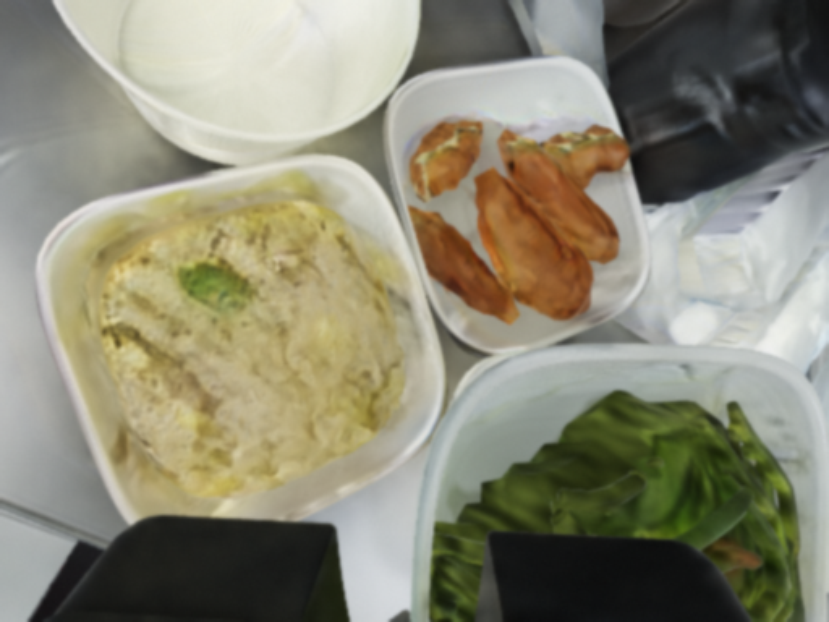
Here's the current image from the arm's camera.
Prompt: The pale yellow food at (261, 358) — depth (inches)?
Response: 8.4

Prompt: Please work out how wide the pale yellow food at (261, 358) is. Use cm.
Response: 11.8

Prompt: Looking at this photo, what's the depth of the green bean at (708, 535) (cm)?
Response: 13.9

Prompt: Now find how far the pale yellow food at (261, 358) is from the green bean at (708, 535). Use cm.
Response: 16.1

